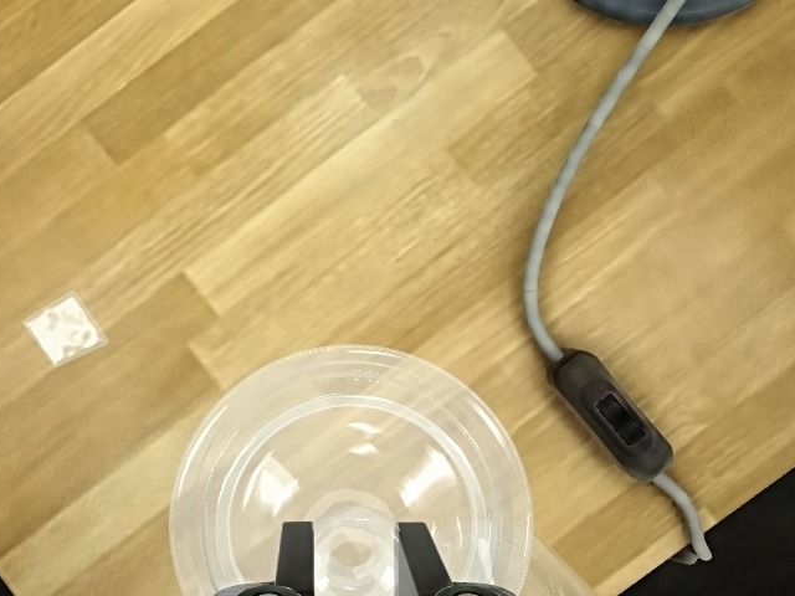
Can you tell how far the small translucent square at 72,340 is from the camera?
approx. 29.2 cm
From the tips of the fingers, how far forward along the approach axis is the inline switch at 574,376?
approx. 12.6 cm
How far would the fingers have to move in a straight line to touch the lamp power cord at 627,67?
approx. 22.4 cm
How far left/right must the TCP travel to sit in line with the inline switch at 574,376?
9.9 cm to the right
Straight-line distance, gripper fingertips to the grey inline switch cable at 667,483?
approx. 19.8 cm
